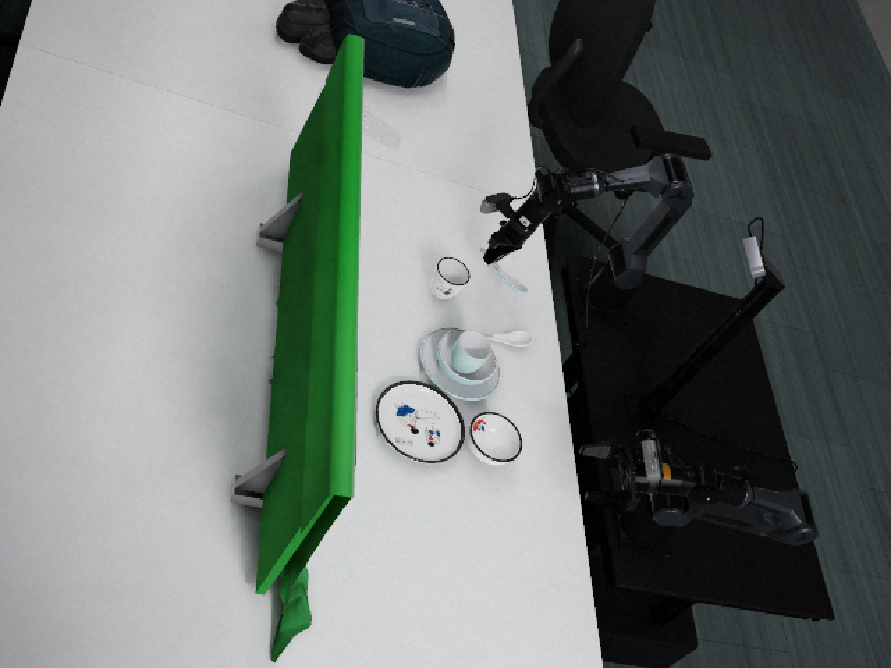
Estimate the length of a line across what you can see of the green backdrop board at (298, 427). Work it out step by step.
Real size: about 113.1 cm
Edges: (275, 660), (336, 55)
Size in the image = sqrt((336 - 275)^2 + (660 - 55)^2) = 608 px
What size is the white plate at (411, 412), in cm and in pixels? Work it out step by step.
Real size: about 18.7 cm
Edges: (385, 388), (453, 456)
Size in the image = sqrt((453 - 385)^2 + (456 - 388)^2) = 96 px
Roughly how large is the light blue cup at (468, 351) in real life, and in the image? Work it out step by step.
Real size: about 9.0 cm
Edges: (453, 367), (484, 336)
Size in the image = sqrt((484 - 453)^2 + (367 - 336)^2) = 44 px
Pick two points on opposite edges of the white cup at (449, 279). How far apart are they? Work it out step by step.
Real size: about 9.2 cm
Edges: (440, 298), (459, 260)
Size in the image = sqrt((459 - 440)^2 + (298 - 260)^2) = 42 px
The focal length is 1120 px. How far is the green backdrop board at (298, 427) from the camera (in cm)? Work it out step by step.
Depth = focal length * real size / size in the image = 1120 * 113.1 / 608 = 208.3 cm
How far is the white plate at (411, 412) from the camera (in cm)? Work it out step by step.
Depth = focal length * real size / size in the image = 1120 * 18.7 / 96 = 218.2 cm
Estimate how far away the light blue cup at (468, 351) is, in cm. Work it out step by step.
Depth = focal length * real size / size in the image = 1120 * 9.0 / 44 = 229.1 cm
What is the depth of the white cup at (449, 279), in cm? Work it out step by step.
Depth = focal length * real size / size in the image = 1120 * 9.2 / 42 = 245.3 cm
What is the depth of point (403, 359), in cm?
228.4
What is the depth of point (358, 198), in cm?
190.4
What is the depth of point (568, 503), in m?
2.239
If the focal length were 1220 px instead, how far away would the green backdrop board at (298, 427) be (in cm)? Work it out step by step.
Depth = focal length * real size / size in the image = 1220 * 113.1 / 608 = 226.9 cm
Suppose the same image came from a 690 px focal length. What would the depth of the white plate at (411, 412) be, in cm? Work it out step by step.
Depth = focal length * real size / size in the image = 690 * 18.7 / 96 = 134.4 cm
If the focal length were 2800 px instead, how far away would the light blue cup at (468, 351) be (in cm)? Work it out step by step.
Depth = focal length * real size / size in the image = 2800 * 9.0 / 44 = 572.7 cm
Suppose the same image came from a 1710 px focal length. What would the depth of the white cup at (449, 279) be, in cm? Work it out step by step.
Depth = focal length * real size / size in the image = 1710 * 9.2 / 42 = 374.6 cm
